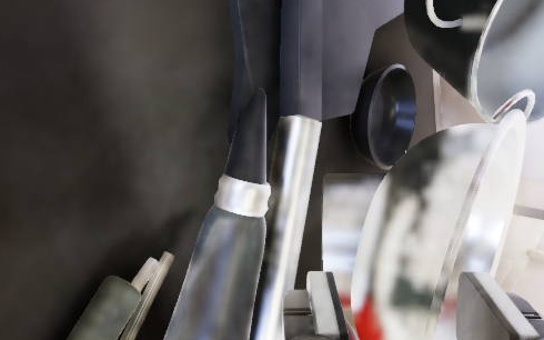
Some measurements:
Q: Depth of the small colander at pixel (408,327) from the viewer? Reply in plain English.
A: The distance from the camera to the small colander at pixel (408,327) is 16.0 cm.
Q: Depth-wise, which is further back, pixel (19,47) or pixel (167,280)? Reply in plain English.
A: Of pixel (19,47) and pixel (167,280), the more distant from the viewpoint is pixel (167,280).
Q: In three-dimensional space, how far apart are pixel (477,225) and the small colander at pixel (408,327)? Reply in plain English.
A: The real-world distance between pixel (477,225) and the small colander at pixel (408,327) is approximately 8.9 cm.
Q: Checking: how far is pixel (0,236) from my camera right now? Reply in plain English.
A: The camera sees pixel (0,236) at a depth of 12.6 cm.
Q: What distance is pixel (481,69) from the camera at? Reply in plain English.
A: Along the camera's viewing axis, pixel (481,69) is 23.3 cm out.
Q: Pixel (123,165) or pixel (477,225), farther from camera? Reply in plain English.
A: Comparing pixel (477,225) and pixel (123,165), the more distant object is pixel (477,225).
